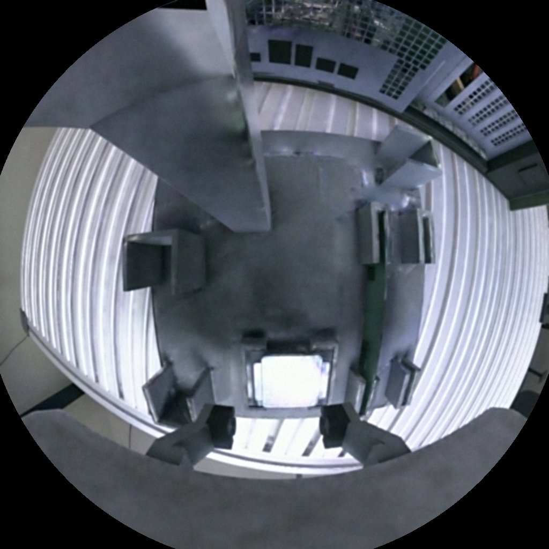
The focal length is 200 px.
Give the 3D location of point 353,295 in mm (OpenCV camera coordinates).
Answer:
(53, 14, 127)

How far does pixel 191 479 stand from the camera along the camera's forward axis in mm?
31

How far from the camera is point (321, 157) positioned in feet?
0.402

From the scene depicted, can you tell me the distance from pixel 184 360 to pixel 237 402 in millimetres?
52

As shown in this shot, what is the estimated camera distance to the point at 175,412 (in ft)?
0.356

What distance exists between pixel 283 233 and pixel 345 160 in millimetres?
72

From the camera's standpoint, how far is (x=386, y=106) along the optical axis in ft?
0.377

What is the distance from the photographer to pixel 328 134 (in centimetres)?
12.1

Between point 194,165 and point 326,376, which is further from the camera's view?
point 326,376

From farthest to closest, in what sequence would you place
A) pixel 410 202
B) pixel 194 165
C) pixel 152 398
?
pixel 410 202, pixel 152 398, pixel 194 165

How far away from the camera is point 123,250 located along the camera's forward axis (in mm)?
89

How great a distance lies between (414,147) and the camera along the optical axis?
98mm

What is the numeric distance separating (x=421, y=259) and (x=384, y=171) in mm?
72

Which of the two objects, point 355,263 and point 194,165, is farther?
point 355,263

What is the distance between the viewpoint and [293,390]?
117 millimetres

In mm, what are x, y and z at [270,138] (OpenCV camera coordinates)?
(-3, -98, 122)

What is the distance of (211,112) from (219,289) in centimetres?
11.6

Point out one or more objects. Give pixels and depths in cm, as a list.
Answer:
- silver processor chip [281,377]: 11.7 cm
